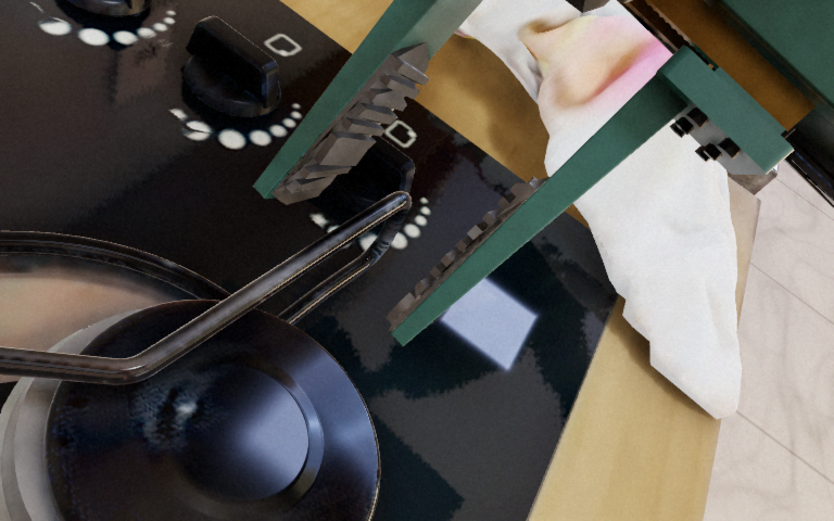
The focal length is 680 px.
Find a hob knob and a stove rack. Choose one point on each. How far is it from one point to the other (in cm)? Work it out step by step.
Hob knob: pixel (236, 88), depth ≈ 22.8 cm
Stove rack: pixel (47, 367), depth ≈ 10.7 cm
Offset across the image ≈ 7.5 cm
Depth offset = 22.8 - 10.7 = 12.1 cm
Distance = √(offset across the image² + depth offset²) = √(7.5² + 12.1²) = 14.2 cm
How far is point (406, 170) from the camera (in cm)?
22.1
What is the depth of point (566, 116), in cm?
27.2
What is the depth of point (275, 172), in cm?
15.2
